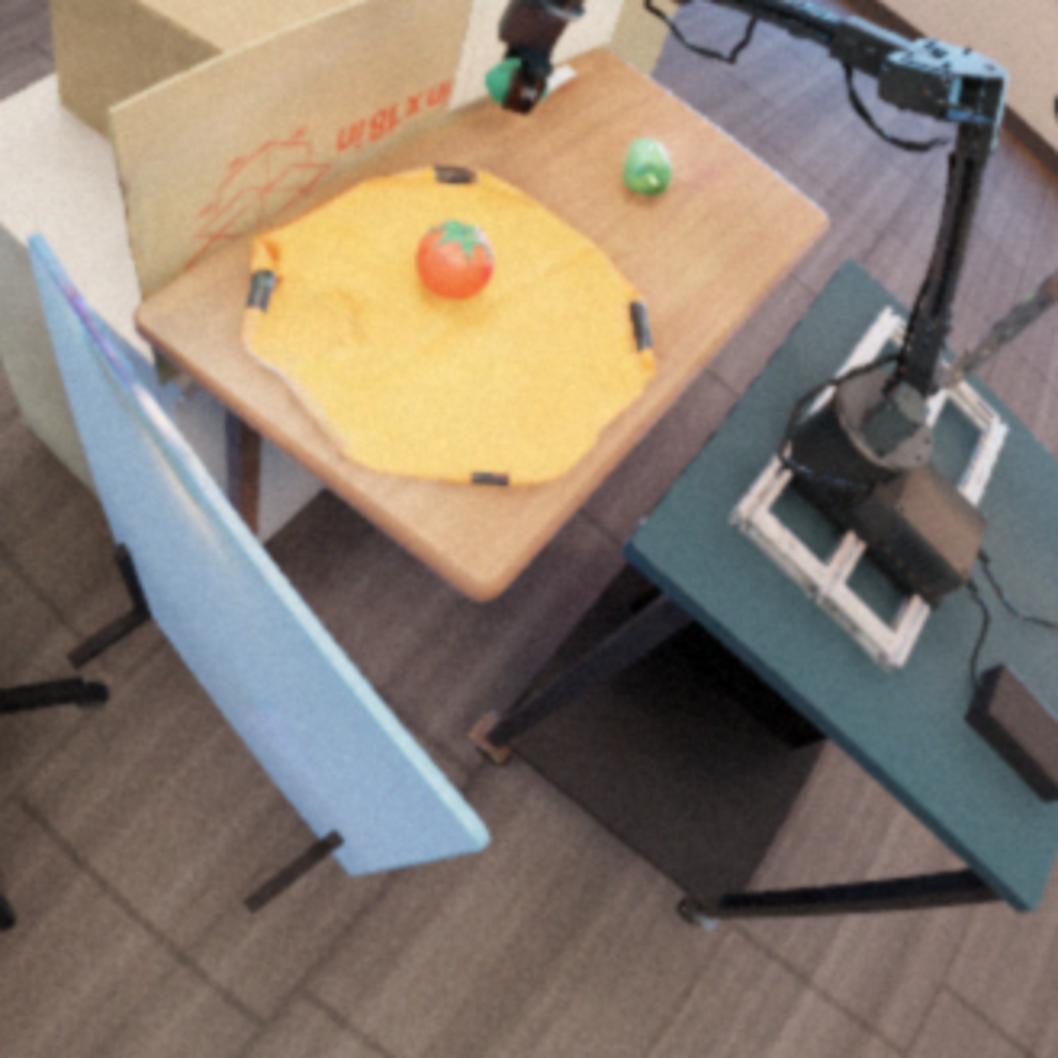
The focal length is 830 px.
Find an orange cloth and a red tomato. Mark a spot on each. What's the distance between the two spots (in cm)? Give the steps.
Orange cloth: at (393, 384), depth ≈ 57.3 cm
Red tomato: at (467, 258), depth ≈ 57.5 cm
Gap in the image plane ≈ 10.8 cm
Depth gap = 57.5 - 57.3 = 0.2 cm
Straight-line distance = sqrt(gap in the image plane^2 + depth gap^2) = sqrt(10.8^2 + 0.2^2) = 10.8 cm
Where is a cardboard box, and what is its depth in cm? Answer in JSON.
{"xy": [274, 98], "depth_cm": 51.4}
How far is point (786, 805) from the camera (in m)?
1.221
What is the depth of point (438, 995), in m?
1.112
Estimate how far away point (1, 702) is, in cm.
99.0
